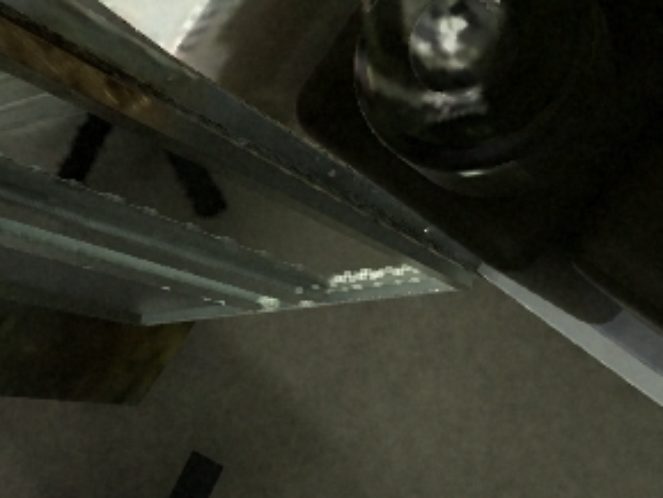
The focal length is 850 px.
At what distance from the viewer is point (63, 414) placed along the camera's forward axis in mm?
1303

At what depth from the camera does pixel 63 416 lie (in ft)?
4.270

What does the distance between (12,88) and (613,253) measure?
0.299m

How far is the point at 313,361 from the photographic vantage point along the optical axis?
1.124 m

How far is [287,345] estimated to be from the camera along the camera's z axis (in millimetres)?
1146

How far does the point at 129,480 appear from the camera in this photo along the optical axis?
48.06 inches

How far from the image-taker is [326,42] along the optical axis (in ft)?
0.974

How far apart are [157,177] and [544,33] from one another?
37.5 cm

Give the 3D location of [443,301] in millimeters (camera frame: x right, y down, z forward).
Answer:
(136, 62, 1057)

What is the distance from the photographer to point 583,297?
11.65 inches

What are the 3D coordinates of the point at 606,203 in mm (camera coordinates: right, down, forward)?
(77, -13, 241)

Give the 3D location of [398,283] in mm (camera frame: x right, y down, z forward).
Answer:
(68, 34, 897)

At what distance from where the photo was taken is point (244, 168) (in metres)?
0.499

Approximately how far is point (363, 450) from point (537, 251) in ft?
2.836

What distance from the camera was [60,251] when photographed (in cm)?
67.5
